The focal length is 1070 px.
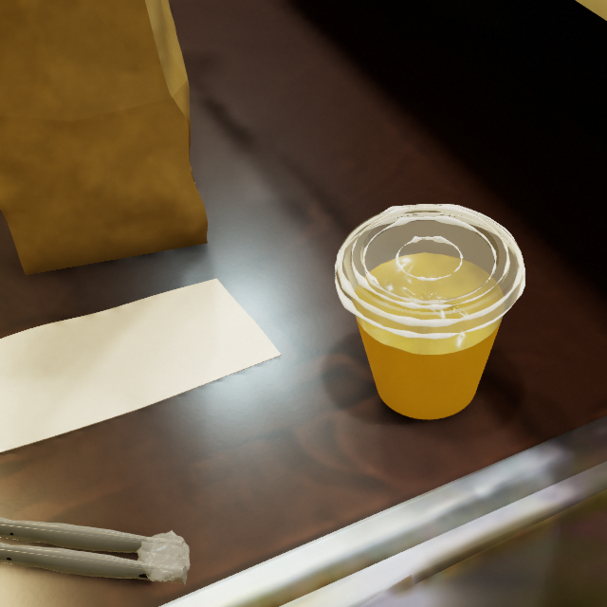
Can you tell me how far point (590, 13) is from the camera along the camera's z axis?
67.9 centimetres

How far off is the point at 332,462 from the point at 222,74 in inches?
15.16

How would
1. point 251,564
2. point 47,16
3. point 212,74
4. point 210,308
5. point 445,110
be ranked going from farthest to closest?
point 212,74, point 445,110, point 210,308, point 47,16, point 251,564

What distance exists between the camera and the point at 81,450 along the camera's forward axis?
540 mm

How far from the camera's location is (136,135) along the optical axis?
59.5 cm

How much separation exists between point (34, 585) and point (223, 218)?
273 mm

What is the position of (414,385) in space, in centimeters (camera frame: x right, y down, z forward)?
(5.3, 3.9, 51.6)

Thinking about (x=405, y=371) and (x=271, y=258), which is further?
(x=271, y=258)

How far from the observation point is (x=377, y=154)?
71.8 centimetres

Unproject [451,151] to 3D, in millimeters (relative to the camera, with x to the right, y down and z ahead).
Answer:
(99, -101, 715)

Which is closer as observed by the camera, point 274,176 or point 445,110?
point 274,176

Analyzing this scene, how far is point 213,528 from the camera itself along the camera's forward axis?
499 mm

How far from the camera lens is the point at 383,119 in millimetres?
749

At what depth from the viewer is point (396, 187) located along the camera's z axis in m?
0.689

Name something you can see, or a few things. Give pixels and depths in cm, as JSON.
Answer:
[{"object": "white paper napkin", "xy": [99, 381], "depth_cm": 57.1}, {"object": "pale grey utensil", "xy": [155, 557], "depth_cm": 47.8}]

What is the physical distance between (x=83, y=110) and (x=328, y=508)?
0.816 feet

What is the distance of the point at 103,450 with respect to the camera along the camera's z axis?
539 mm

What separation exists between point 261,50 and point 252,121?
10.1 centimetres
